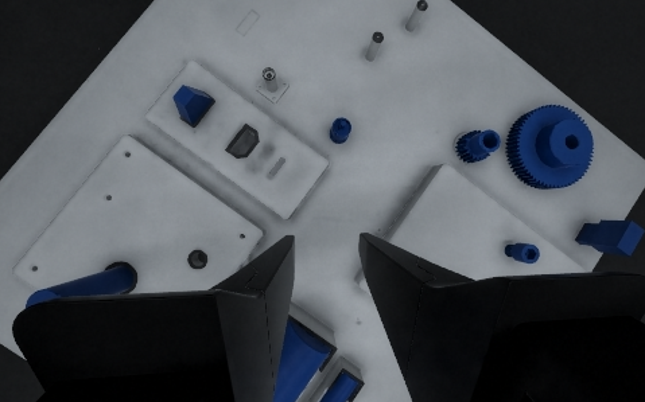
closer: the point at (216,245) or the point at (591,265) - the point at (216,245)
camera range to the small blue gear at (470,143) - 6.3 inches
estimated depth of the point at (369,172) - 6.6 inches
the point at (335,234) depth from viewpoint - 6.5 inches
